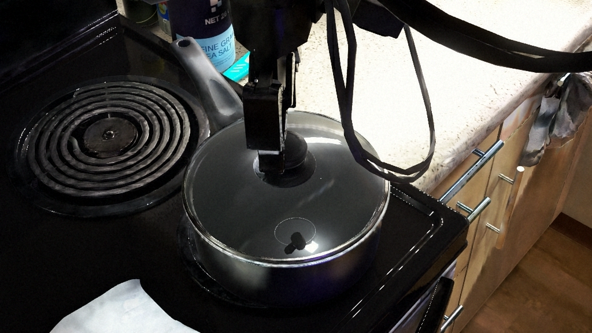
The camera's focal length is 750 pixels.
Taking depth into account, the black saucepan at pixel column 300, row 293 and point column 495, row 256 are 93.0 cm apart.
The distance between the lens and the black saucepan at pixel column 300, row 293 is 67.0 cm.
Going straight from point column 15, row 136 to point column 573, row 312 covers 137.7 cm.
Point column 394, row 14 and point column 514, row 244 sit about 143.9 cm from each other.
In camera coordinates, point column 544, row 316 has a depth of 176.1 cm.
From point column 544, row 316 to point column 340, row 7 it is 153.9 cm.
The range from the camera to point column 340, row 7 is 39.4 cm.
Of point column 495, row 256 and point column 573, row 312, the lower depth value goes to point column 495, row 256.
